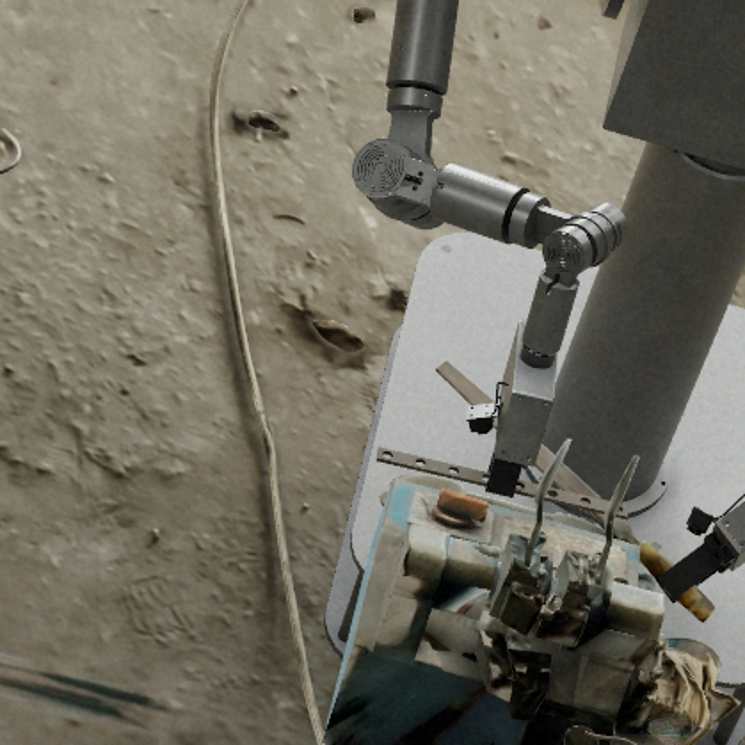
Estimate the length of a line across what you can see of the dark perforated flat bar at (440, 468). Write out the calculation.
Actual size ~ 11.4 cm
Opposite edges: (377, 453), (481, 478)
Size in pixels = sqrt((481 - 377)**2 + (478 - 453)**2) = 107 px
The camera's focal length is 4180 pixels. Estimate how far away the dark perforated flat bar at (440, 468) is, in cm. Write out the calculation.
Distance = focal length * actual size / size in pixels = 4180 * 11.4 / 107 = 445.3 cm
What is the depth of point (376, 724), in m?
4.355
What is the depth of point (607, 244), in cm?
429.5
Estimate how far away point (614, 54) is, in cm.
616.8
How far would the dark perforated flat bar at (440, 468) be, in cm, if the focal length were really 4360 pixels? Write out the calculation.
Distance = focal length * actual size / size in pixels = 4360 * 11.4 / 107 = 464.5 cm
